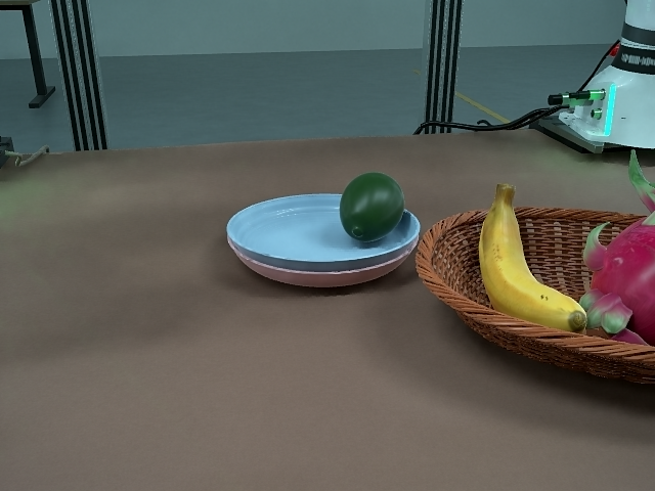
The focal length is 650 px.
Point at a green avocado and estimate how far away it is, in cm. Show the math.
Location: (362, 213)
Opposite edges: (346, 231), (395, 181)
Span in pixels = sqrt((395 - 346)^2 + (231 - 181)^2) = 70 px
Physical span: about 7.5 cm
Depth = focal length * physical span / span in pixels = 650 * 7.5 / 70 = 69.6 cm
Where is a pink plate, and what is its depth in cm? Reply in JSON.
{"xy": [335, 277], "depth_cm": 59.6}
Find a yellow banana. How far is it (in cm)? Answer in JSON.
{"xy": [567, 315], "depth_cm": 44.3}
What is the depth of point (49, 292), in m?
0.614
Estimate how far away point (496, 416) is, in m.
0.452
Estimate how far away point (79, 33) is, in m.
1.400
